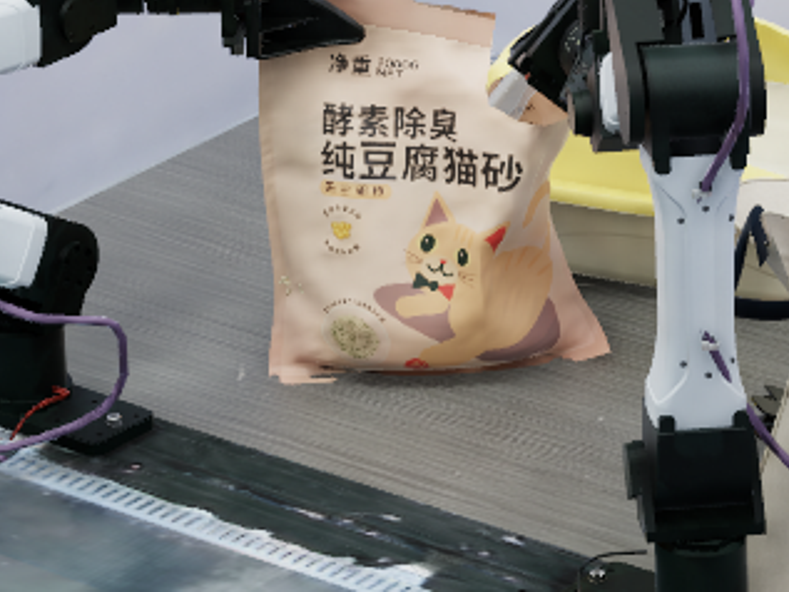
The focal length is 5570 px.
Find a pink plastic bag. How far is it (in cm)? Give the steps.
Position in the image: (426, 162)
Edges: (424, 2), (439, 375)
Apparent span = √((439 − 424)² + (375 − 2)²) = 373 px
Real span ≈ 27.8 cm
Distance = focal length × real span ÷ apparent span = 5570 × 27.8 ÷ 373 = 415.1 cm
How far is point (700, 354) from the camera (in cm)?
367.6
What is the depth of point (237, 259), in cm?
435.2
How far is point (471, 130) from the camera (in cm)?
408.3
